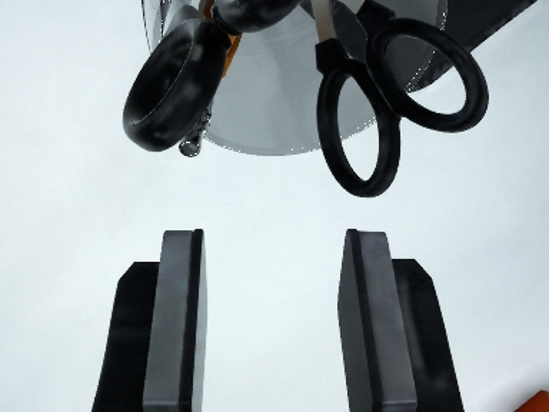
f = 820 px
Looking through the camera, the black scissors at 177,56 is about 7.8 inches away.
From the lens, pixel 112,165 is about 14.8 inches away.
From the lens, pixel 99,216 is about 15.6 inches away.
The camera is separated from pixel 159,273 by 5.0 inches.
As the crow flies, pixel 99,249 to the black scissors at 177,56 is 9.1 inches.
